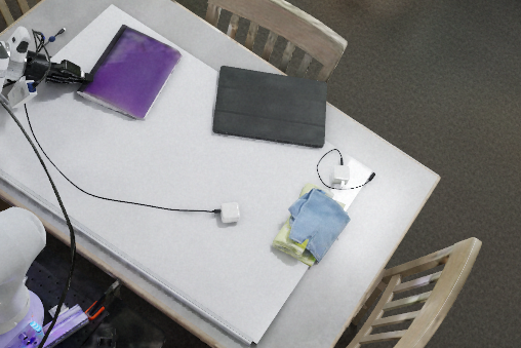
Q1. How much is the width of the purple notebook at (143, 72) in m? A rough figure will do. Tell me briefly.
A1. Best guess: 0.2 metres.

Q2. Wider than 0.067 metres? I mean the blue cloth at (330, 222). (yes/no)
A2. yes

